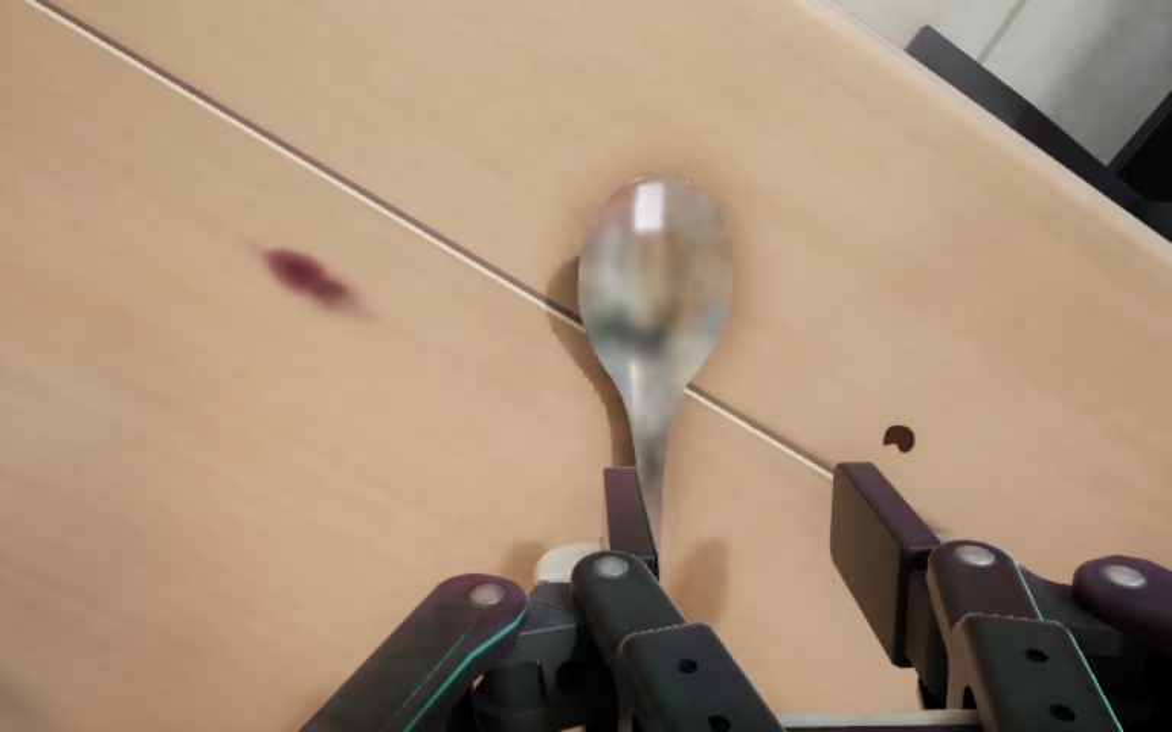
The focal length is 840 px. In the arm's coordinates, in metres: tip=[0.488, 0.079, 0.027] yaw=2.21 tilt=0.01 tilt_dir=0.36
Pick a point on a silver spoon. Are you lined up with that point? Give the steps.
Silver spoon: pixel (679, 307)
Where the gripper would land: (703, 437)
Offset right in the image ~ -0.007 m
Offset up in the image ~ 0.034 m
Image right, in the arm's axes = (cos(yaw), sin(yaw)) = (cos(2.21), sin(2.21)) = (-0.597, 0.803)
Image up, in the arm's axes = (-sin(yaw), cos(yaw)) = (-0.803, -0.597)
Move = offset right * image right + offset up * image up = -0.007 * (-0.597, 0.803) + 0.034 * (-0.803, -0.597) = (-0.023, -0.026) m
Goal = tip + move = (0.488, 0.079) + (-0.023, -0.026) = (0.465, 0.053) m
Length of the move = sqrt((-0.023)**2 + (-0.026)**2) = 0.035 m
Lined up (within 0.02 m)? 0.035 >= 0.02, so no
